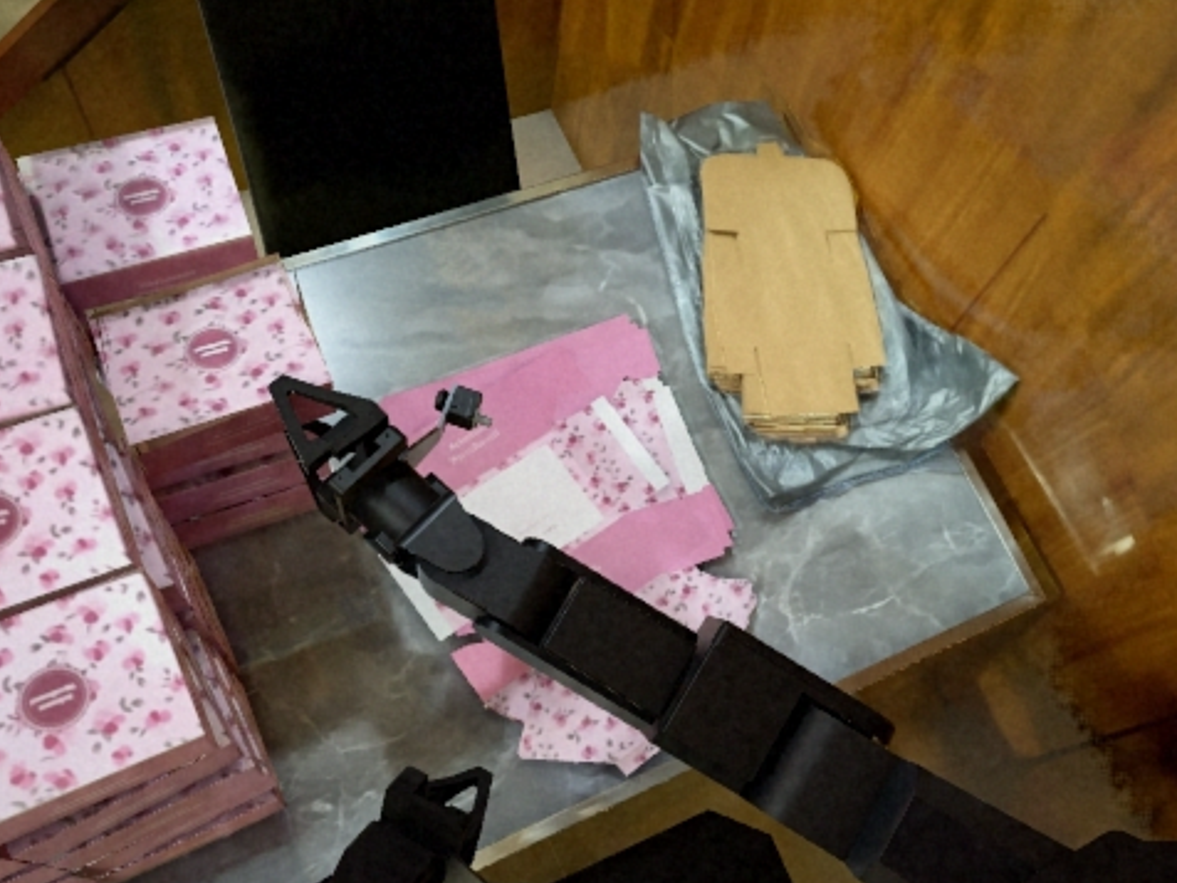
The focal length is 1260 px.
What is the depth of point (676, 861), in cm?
159.0
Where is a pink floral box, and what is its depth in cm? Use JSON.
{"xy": [238, 777], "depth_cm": 90.7}
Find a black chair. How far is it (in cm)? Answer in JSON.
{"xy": [409, 112], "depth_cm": 143.9}
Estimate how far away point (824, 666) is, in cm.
122.5
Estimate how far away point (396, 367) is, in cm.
125.6
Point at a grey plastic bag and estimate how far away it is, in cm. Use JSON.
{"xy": [913, 389], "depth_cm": 132.8}
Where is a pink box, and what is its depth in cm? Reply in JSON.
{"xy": [1, 698], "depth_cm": 75.1}
